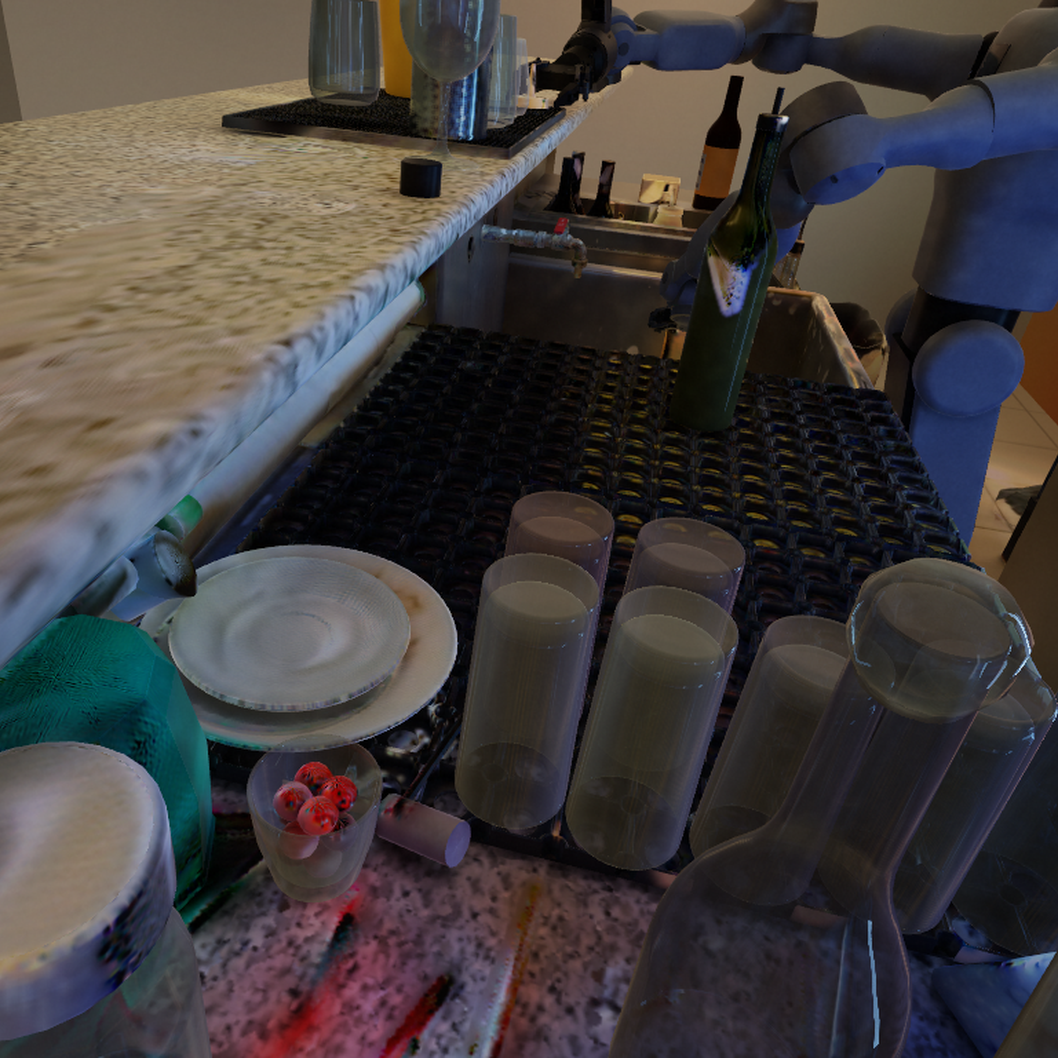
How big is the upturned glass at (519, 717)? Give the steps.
True size ≈ 15.1 cm
Edges: (501, 827), (546, 555)
Apparent size = √((546 - 501)² + (827 - 555)²) = 276 px
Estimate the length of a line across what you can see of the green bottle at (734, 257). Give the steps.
True size ≈ 6.9 cm
Edges: (704, 249), (772, 267)
Apparent size = √((772 - 704)² + (267 - 249)²) = 70 px
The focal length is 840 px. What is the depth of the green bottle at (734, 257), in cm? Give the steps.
Depth = focal length × true size / apparent size = 840 × 6.9 / 70 = 82.8 cm
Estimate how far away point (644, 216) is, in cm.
189.8
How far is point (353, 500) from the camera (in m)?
0.747
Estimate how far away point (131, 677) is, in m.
0.381
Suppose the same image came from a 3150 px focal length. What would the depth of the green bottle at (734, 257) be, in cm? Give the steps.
Depth = focal length × true size / apparent size = 3150 × 6.9 / 70 = 310.5 cm
